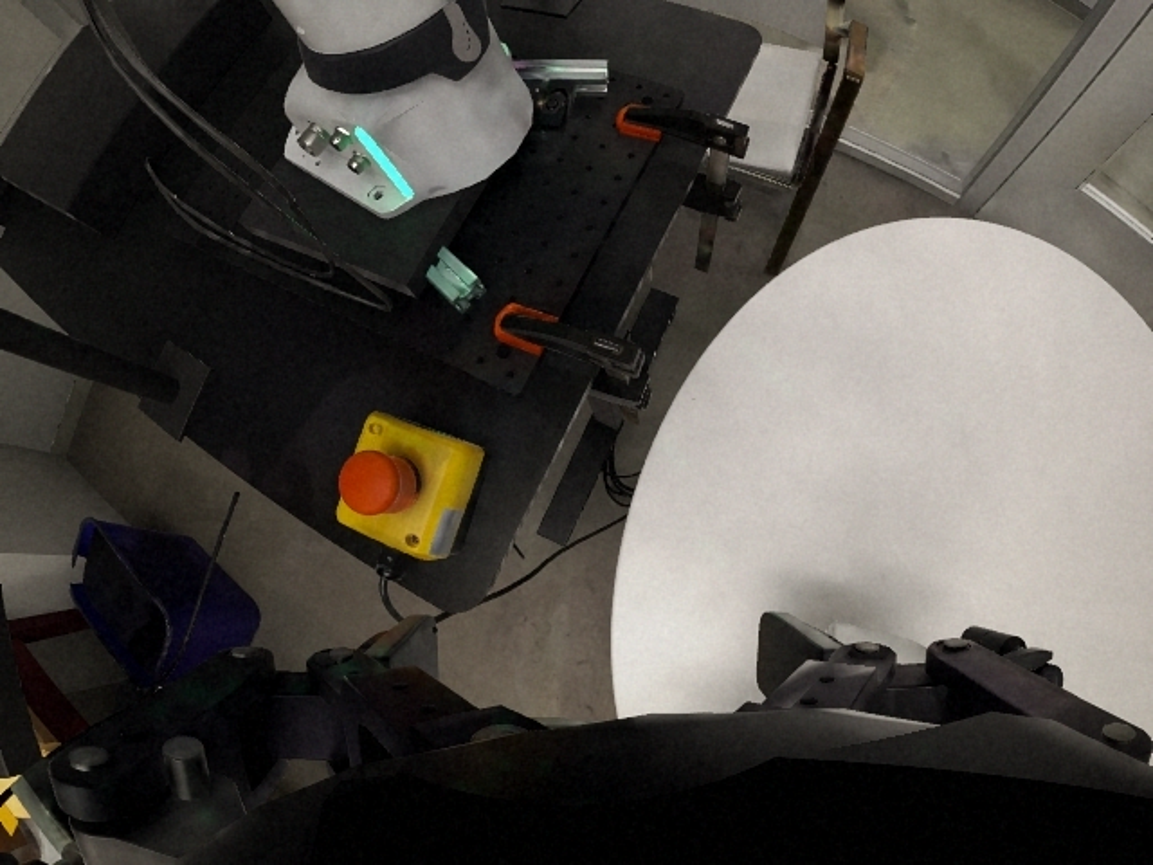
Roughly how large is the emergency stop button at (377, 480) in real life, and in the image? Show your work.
Physical size ≈ 3.5 cm
Edge pixels: (377, 450), (377, 514)
Size in the image = 514 - 450 = 64 px
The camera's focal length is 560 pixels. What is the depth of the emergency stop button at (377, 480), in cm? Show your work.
Depth = focal length × physical size / size in the image = 560 × 3.5 / 64 = 30.6 cm
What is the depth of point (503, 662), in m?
1.18
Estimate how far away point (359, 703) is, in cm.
6.7
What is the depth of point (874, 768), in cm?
1.4
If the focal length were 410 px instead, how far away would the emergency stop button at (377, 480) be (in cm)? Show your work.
Depth = focal length × physical size / size in the image = 410 × 3.5 / 64 = 22.4 cm
